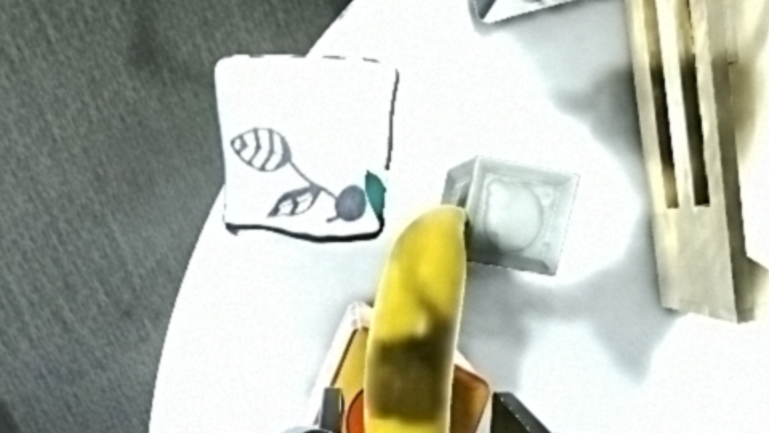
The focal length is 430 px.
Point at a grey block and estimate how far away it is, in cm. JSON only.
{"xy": [508, 212], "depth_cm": 22.2}
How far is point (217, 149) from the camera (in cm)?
99.2
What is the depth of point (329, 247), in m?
0.279
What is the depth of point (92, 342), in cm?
105.1
